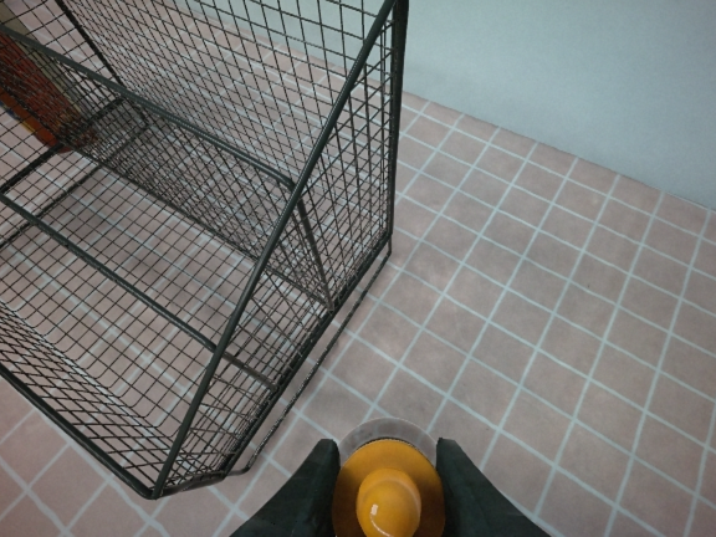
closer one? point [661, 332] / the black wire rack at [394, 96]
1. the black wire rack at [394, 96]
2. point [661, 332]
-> 1.
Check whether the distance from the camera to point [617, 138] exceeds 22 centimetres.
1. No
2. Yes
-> 2.
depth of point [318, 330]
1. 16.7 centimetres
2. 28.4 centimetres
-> 2.
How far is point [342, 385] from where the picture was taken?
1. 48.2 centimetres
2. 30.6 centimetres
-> 2.
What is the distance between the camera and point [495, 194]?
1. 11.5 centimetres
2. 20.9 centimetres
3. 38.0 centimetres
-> 3.
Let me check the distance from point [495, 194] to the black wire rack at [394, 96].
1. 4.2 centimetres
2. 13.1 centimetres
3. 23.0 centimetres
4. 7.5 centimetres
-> 3.
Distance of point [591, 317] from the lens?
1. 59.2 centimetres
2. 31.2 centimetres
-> 2.
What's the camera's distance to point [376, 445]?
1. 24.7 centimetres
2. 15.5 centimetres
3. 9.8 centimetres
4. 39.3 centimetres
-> 3.
